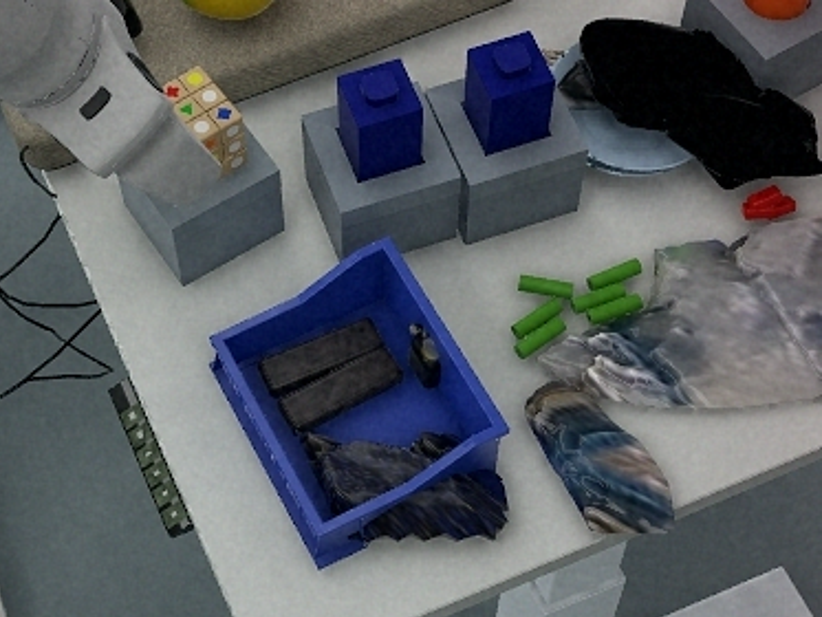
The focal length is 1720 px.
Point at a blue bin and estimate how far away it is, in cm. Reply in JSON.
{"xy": [340, 441], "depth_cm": 122.1}
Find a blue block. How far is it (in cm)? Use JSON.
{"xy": [369, 100], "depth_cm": 118.2}
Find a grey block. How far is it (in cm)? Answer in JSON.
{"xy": [492, 197], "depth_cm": 124.9}
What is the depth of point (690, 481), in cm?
119.2
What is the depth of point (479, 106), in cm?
122.1
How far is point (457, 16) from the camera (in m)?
1.39
